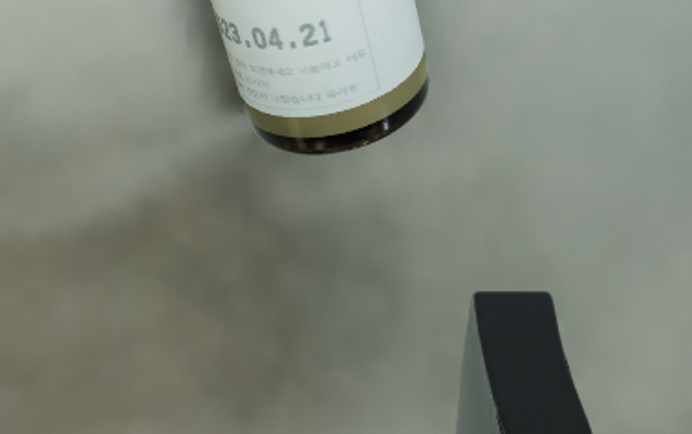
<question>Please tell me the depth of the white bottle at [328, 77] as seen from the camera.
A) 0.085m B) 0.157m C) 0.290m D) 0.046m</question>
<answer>B) 0.157m</answer>
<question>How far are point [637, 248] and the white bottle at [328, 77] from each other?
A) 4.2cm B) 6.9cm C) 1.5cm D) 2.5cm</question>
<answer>B) 6.9cm</answer>
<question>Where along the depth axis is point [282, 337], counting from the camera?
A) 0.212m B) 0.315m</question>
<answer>A) 0.212m</answer>
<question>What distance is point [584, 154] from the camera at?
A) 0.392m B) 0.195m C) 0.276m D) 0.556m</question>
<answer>B) 0.195m</answer>
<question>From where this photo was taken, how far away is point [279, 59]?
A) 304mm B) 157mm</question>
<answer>B) 157mm</answer>
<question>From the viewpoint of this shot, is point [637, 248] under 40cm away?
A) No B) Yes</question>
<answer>B) Yes</answer>
